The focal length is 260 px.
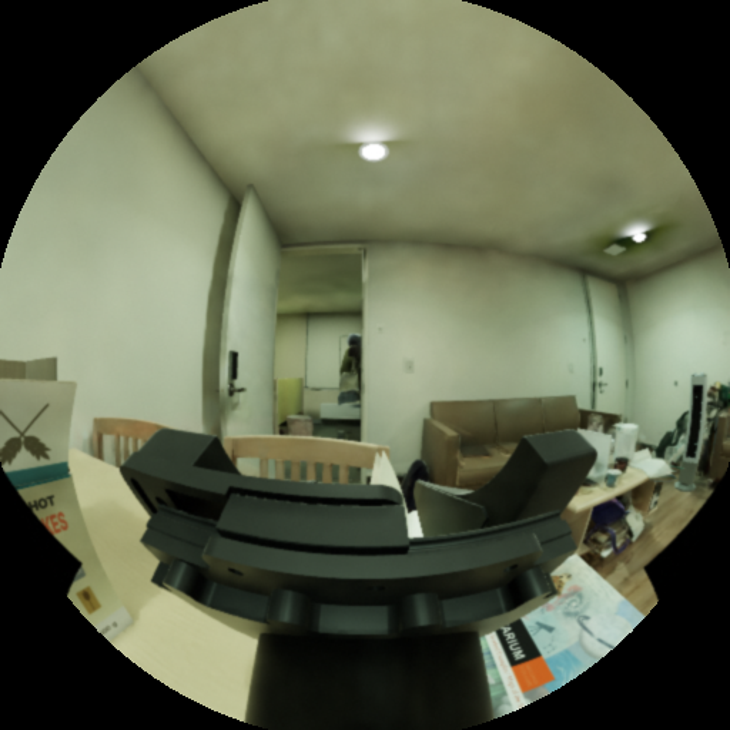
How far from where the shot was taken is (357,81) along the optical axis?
0.72 meters

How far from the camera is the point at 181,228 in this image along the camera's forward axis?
43.17 inches

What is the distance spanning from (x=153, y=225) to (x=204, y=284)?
1.930 feet

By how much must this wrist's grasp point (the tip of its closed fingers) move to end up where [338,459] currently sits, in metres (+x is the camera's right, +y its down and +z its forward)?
(-0.070, 0.175, 0.505)

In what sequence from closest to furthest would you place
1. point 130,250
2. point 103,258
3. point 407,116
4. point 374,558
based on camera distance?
point 374,558
point 103,258
point 130,250
point 407,116

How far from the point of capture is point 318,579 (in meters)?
0.02

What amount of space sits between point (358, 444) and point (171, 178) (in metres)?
1.63

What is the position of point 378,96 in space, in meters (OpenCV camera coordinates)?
(0.069, -1.377, 0.819)

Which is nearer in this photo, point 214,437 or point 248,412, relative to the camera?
point 214,437

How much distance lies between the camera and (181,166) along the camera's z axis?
920 millimetres

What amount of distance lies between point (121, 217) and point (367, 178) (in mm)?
1572

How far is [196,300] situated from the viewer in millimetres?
1355

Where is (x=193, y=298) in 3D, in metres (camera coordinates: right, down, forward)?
(-1.057, -0.408, 1.323)

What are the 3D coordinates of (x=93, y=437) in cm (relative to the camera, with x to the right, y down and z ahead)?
(-101.5, 26.9, 56.1)

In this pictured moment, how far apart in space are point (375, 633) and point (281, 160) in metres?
1.97

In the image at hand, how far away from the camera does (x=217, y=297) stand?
5.265 ft

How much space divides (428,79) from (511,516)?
5.164ft

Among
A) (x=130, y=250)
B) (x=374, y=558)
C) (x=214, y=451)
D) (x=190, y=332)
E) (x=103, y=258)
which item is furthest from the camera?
(x=190, y=332)

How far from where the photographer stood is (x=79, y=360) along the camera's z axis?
0.55 meters

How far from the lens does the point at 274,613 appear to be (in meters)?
0.02

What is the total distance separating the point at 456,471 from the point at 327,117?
234.6 centimetres

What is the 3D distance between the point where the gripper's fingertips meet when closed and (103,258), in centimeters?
127.5

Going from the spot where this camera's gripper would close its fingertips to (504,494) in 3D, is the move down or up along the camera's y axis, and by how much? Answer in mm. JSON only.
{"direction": "up", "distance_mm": 42}

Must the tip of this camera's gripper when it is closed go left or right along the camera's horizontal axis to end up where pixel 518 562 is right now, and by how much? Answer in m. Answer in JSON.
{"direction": "right", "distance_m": 0.021}

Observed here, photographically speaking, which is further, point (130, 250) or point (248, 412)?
point (248, 412)

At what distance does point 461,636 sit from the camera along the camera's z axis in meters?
0.03

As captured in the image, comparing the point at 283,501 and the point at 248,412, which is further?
the point at 248,412
